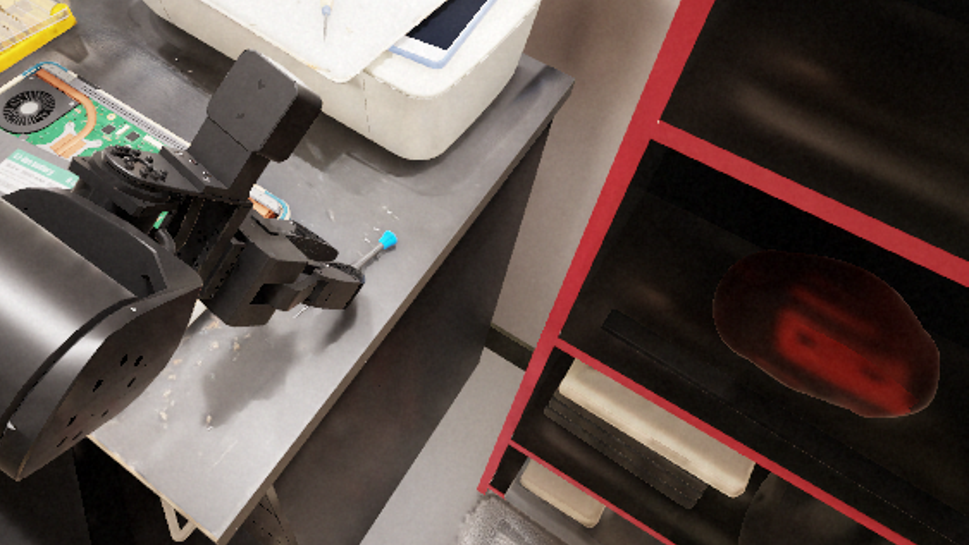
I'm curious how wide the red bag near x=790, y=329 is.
0.133 m
